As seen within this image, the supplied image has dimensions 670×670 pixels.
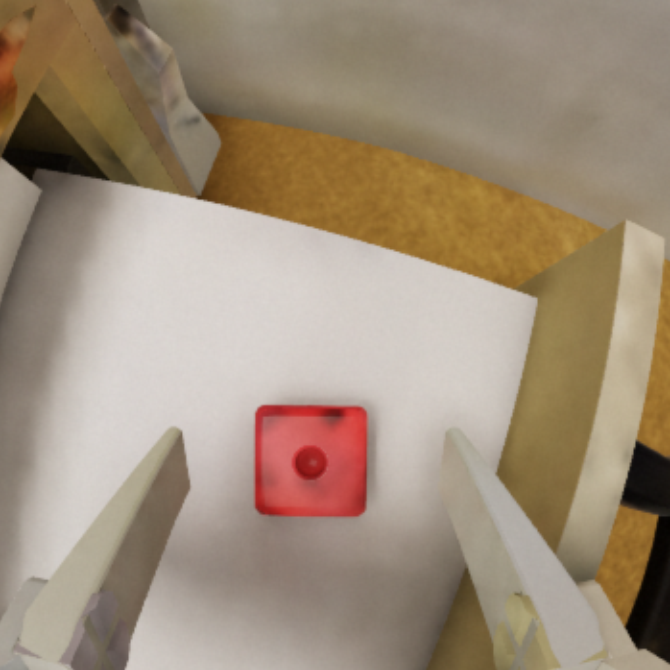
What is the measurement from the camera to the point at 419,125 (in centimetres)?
28.3

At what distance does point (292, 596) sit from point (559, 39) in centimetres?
25.3

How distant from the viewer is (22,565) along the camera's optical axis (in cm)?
16.6

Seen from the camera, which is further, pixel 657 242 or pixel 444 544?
pixel 444 544

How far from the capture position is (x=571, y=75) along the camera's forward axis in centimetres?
18.7

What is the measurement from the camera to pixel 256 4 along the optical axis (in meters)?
0.197

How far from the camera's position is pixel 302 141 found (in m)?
0.326

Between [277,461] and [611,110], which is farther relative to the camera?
[611,110]

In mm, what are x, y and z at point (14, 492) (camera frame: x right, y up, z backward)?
(-138, -66, -171)

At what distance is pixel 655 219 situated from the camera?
0.921ft

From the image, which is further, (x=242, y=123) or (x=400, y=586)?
(x=242, y=123)

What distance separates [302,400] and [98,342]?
8.6 centimetres

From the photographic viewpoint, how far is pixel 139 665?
0.163 meters

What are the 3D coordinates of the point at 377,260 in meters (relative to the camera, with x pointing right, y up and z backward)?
(0.017, 0.029, -0.190)

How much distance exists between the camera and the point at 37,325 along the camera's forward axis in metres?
0.182

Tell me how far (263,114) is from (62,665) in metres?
0.332

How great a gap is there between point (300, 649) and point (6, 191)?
223 mm

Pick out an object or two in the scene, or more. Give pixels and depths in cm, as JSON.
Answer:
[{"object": "red block", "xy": [296, 473], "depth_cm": 14.3}]
